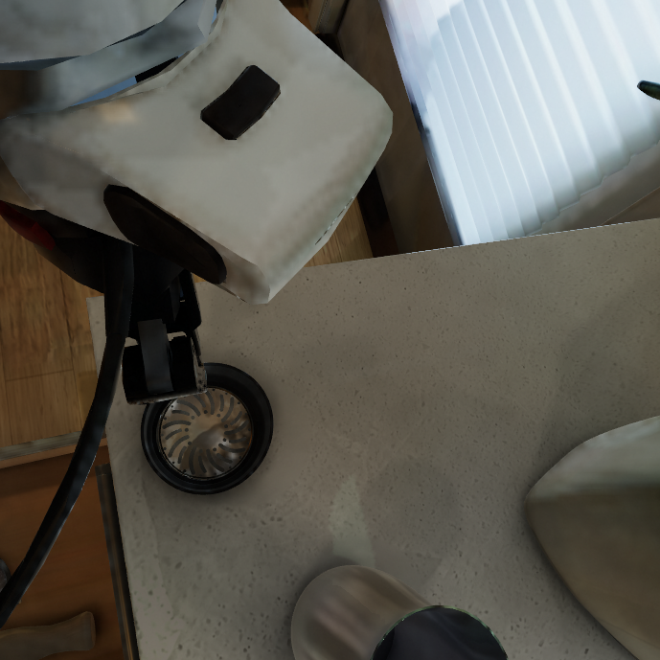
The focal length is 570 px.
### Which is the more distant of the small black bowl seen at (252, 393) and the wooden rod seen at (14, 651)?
The wooden rod.

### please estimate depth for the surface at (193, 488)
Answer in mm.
398 mm.

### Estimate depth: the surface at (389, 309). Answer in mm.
490 mm.

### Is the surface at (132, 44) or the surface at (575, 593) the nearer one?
The surface at (132, 44).

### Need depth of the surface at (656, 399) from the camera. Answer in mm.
532 mm.

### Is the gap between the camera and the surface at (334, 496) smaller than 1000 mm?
Yes.

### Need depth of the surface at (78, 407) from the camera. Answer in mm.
1261 mm.

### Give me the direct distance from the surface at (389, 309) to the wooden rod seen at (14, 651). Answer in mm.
513 mm.

